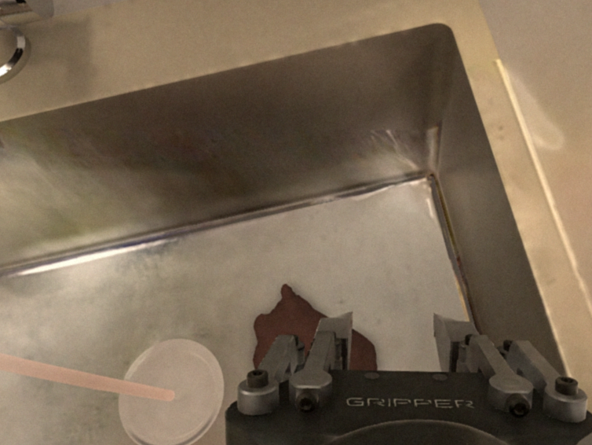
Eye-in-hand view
depth check: the spot at pixel (294,397) vs the spot at pixel (163,20), which is farther the spot at pixel (163,20)
How far back from the lens is the spot at pixel (460,150), in millimeters? 356 millimeters
Is it the spot at pixel (375,4) or the spot at pixel (58,170) that's closer to the camera? the spot at pixel (375,4)
Find the distance between the spot at pixel (344,191) and the camera. I need it in millimeters. 508 millimeters
What's the range from the camera to the spot at pixel (310,170), in millimeters? 468 millimeters
